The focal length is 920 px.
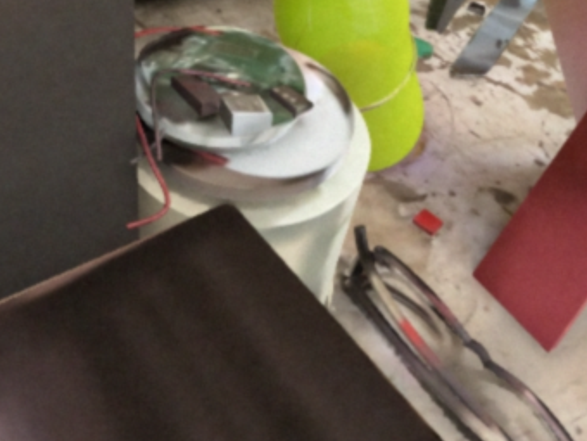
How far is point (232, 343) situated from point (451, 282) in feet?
0.651

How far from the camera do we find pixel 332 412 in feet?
0.784

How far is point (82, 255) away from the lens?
1.076ft

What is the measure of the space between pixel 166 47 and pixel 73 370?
0.457 feet

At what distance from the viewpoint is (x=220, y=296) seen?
0.849 ft

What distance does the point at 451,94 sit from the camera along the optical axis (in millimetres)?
516

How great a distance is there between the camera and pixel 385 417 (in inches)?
9.45

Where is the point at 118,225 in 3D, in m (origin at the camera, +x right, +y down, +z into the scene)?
(-0.061, 0.002, 0.328)

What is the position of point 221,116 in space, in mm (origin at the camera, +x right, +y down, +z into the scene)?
(-24, -35, 312)

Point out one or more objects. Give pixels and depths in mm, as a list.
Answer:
- metal blade (513, 11): 576 mm

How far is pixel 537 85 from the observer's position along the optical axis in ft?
1.740

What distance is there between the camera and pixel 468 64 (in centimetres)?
53.2

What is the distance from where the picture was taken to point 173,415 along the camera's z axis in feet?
0.766
